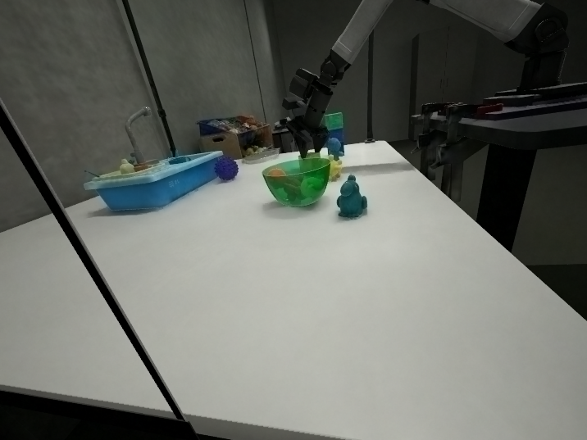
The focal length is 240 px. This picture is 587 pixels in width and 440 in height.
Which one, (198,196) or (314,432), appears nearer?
(314,432)

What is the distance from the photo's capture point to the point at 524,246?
143.8 centimetres

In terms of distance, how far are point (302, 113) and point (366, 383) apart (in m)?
2.470

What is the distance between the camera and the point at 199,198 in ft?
2.377

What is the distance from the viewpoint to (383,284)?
0.271 meters

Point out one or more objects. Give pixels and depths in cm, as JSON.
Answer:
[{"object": "purple blue ball", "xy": [225, 165], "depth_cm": 84.6}, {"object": "dark teal toy", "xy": [350, 191], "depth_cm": 42.1}, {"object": "blue toy sink", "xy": [144, 177], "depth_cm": 63.6}, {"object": "light yellow basket", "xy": [115, 177], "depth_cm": 67.9}, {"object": "grey toy faucet", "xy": [146, 111], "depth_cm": 86.9}, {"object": "green bowl", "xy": [312, 186], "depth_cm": 48.0}]

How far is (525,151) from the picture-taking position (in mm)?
581

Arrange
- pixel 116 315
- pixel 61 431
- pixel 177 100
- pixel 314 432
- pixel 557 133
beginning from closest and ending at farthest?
pixel 116 315 < pixel 314 432 < pixel 557 133 < pixel 61 431 < pixel 177 100

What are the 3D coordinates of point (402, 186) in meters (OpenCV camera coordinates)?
(0.248, -0.076, 0.549)

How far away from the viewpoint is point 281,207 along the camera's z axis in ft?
1.789

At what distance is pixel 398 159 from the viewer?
2.568 feet

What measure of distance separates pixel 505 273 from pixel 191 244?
45.5 centimetres

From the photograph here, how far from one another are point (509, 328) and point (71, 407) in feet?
1.250

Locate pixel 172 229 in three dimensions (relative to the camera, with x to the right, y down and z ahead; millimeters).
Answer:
(-268, 20, 530)

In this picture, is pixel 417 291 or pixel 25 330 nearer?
pixel 417 291

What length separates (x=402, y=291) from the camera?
258 millimetres

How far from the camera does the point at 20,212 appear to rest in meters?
0.776

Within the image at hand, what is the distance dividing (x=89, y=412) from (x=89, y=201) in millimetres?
988
